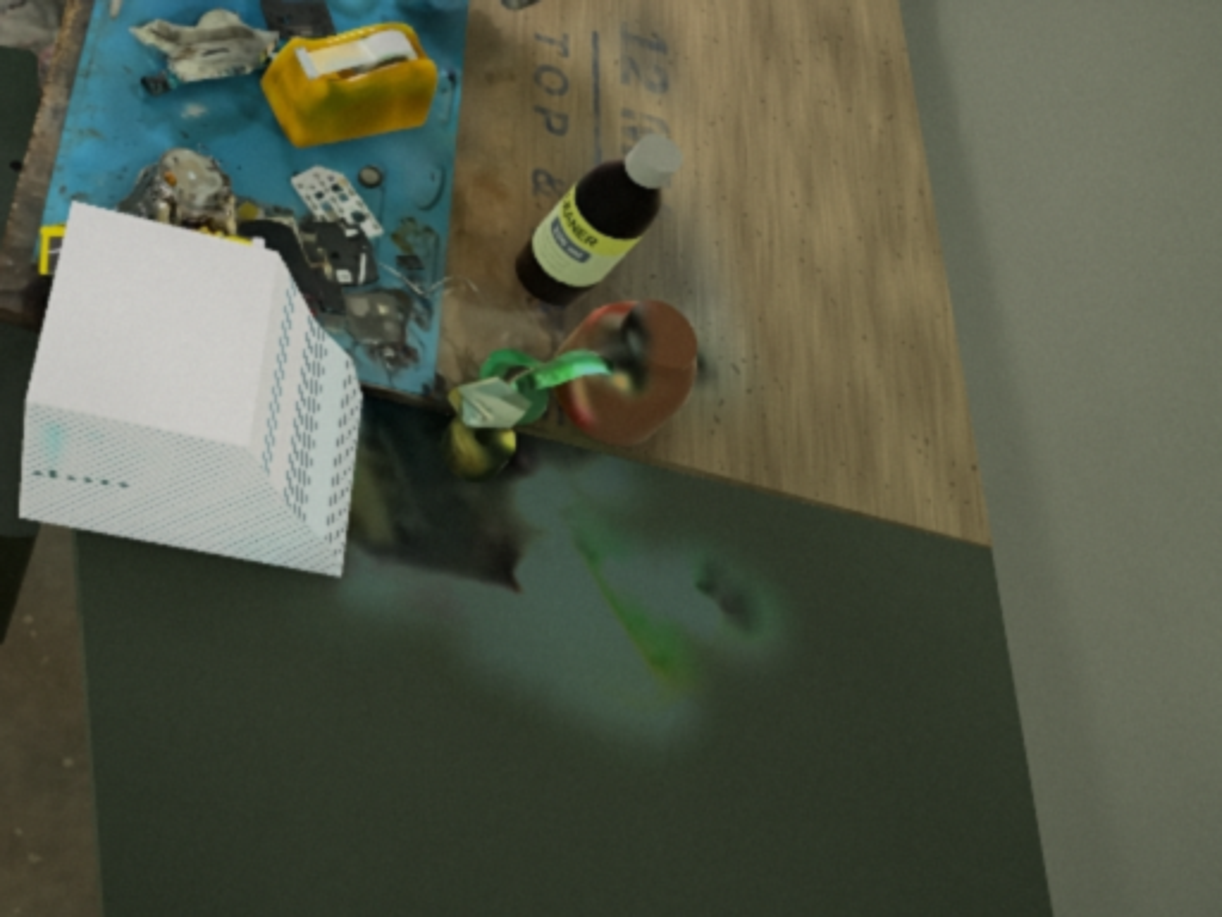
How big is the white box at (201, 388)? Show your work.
Actual span ≈ 17.3 cm
Edges: (172, 546), (229, 240)
Span in the image = √((229 - 172)² + (546 - 240)²) = 311 px
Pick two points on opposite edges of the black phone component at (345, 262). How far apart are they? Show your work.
Actual span ≈ 4.3 cm
Edges: (312, 272), (374, 254)
Span in the image = √((374 - 312)² + (272 - 254)²) = 65 px
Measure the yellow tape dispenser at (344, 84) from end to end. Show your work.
Actual span ≈ 11.2 cm
Edges: (267, 98), (436, 68)
Span in the image = √((436 - 267)² + (98 - 68)²) = 172 px
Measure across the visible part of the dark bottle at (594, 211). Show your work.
Actual span ≈ 5.4 cm
Edges: (570, 188), (632, 247)
Span in the image = √((632 - 570)² + (247 - 188)²) = 86 px
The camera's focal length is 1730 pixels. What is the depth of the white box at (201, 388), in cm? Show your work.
Depth = focal length · actual span / span in the image = 1730 · 17.3 / 311 = 96.2 cm
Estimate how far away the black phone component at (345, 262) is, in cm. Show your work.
Depth = focal length · actual span / span in the image = 1730 · 4.3 / 65 = 114.4 cm
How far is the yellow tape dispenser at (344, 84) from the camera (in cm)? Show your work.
Depth = focal length · actual span / span in the image = 1730 · 11.2 / 172 = 112.7 cm
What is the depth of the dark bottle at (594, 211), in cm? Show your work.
Depth = focal length · actual span / span in the image = 1730 · 5.4 / 86 = 108.6 cm
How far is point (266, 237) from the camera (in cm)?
107.4
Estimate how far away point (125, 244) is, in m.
0.912
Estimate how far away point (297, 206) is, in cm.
110.5
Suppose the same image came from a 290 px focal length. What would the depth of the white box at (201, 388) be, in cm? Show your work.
Depth = focal length · actual span / span in the image = 290 · 17.3 / 311 = 16.1 cm
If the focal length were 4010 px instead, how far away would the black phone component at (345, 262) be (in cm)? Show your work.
Depth = focal length · actual span / span in the image = 4010 · 4.3 / 65 = 265.3 cm
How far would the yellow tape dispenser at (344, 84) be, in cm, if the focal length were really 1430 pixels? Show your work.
Depth = focal length · actual span / span in the image = 1430 · 11.2 / 172 = 93.1 cm
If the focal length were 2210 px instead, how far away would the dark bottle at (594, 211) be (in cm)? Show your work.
Depth = focal length · actual span / span in the image = 2210 · 5.4 / 86 = 138.8 cm
